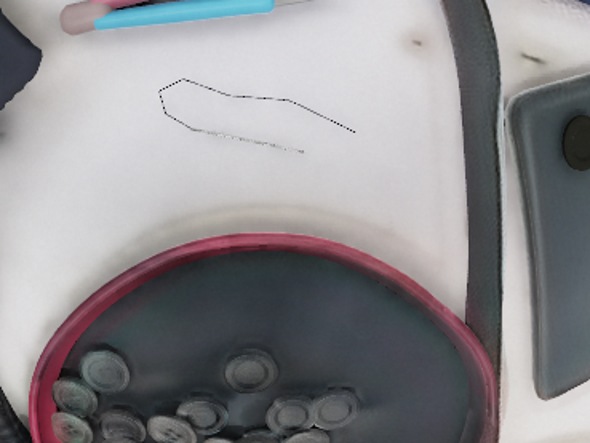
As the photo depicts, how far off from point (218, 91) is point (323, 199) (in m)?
0.058

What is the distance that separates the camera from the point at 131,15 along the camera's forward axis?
5.49 inches

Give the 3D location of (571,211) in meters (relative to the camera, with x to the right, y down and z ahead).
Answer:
(0.129, -0.006, 0.183)

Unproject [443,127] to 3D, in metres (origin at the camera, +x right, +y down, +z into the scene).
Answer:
(0.061, -0.038, 0.175)

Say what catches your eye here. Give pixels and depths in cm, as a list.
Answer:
- round dark grey tray (203, 295): 18.1 cm
- dark rounded slab (576, 235): 18.7 cm
- black strap (470, 43): 16.2 cm

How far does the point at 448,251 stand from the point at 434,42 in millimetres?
88

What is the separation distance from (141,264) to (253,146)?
0.062m

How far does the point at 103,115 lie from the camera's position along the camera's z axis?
159mm

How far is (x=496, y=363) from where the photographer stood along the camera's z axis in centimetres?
20.5

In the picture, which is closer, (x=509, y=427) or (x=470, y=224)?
(x=470, y=224)

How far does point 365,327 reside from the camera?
193 millimetres

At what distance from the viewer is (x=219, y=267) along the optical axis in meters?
0.179

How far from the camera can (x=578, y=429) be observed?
0.240 meters

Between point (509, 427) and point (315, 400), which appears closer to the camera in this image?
point (315, 400)

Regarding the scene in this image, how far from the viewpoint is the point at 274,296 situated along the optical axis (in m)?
0.185

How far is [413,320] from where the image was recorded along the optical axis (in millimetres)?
195

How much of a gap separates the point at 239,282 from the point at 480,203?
0.107 meters

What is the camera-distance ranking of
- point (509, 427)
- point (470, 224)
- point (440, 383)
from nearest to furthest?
point (470, 224), point (440, 383), point (509, 427)
